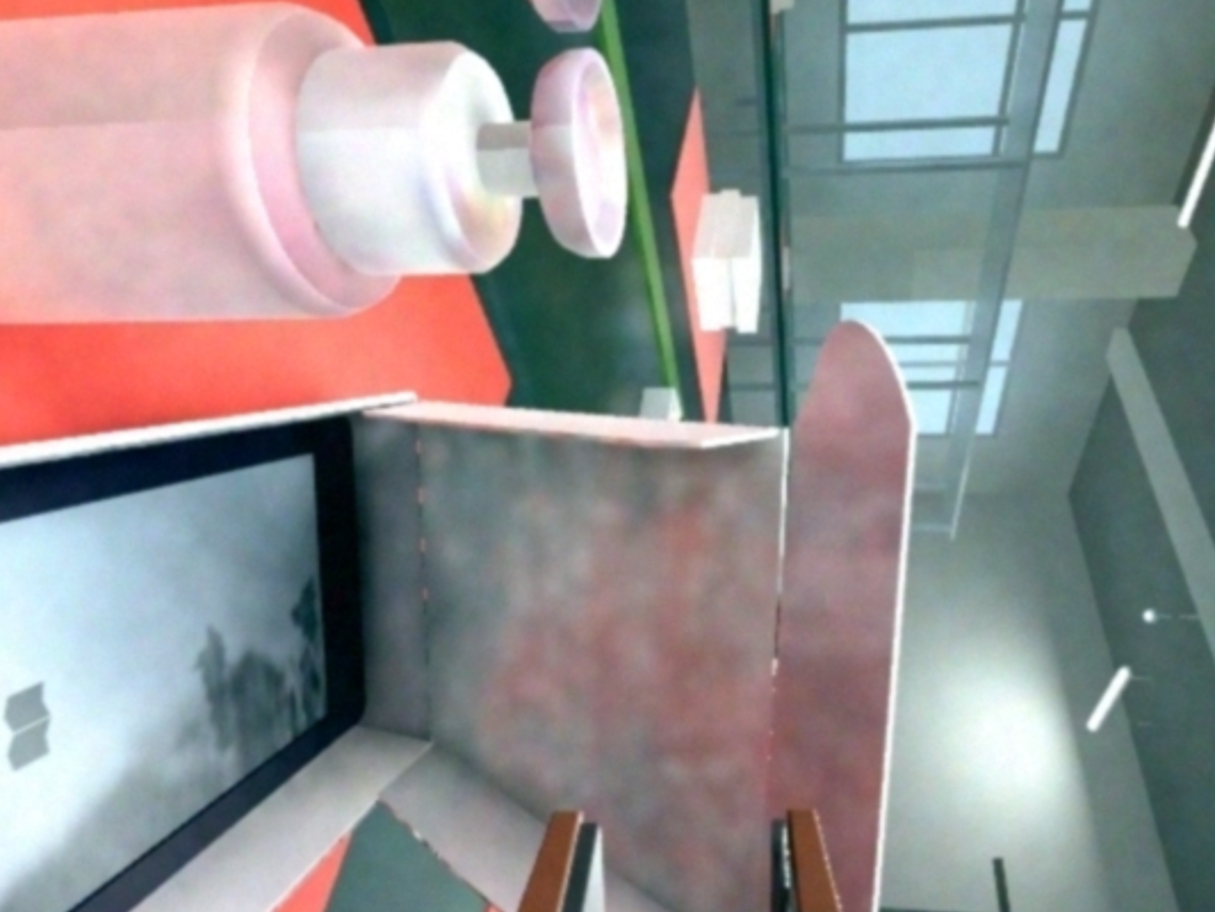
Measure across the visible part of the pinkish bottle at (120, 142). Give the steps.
Real span ≈ 5.6 cm
Endpoints: (118, 13), (124, 321)
Span in the image = √((124 − 118)² + (321 − 13)²) = 308 px
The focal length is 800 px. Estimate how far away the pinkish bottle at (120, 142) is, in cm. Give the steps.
Distance from the camera = focal length × real span ÷ span in the image = 800 × 5.6 ÷ 308 = 14.5 cm
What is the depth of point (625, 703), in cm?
22.2
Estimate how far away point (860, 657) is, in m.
0.17
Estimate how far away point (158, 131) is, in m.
0.13
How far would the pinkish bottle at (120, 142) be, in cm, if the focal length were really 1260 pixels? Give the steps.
Distance from the camera = focal length × real span ÷ span in the image = 1260 × 5.6 ÷ 308 = 22.9 cm
